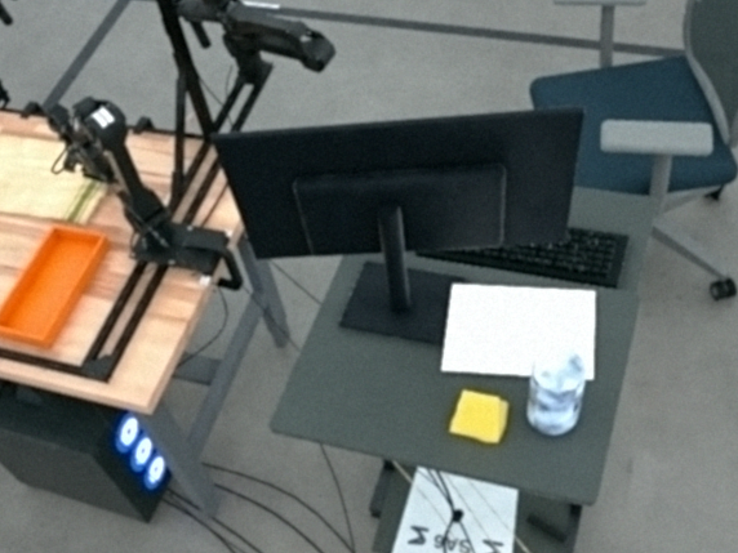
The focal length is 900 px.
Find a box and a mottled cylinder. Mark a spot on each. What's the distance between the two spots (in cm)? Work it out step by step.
Box: at (56, 295), depth ≈ 215.2 cm
Mottled cylinder: at (554, 387), depth ≈ 150.2 cm
Difference across the image ≈ 104.6 cm
Depth difference = 215.2 - 150.2 = 65.0 cm
Straight-line distance = √(difference across the image² + depth difference²) = √(104.6² + 65.0²) = 123.2 cm
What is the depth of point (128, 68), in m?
3.941
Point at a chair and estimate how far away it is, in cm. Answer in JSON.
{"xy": [650, 132], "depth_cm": 223.4}
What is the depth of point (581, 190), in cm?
204.7
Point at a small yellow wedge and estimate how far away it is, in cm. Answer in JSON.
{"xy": [481, 419], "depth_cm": 160.8}
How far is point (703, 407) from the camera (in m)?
2.666
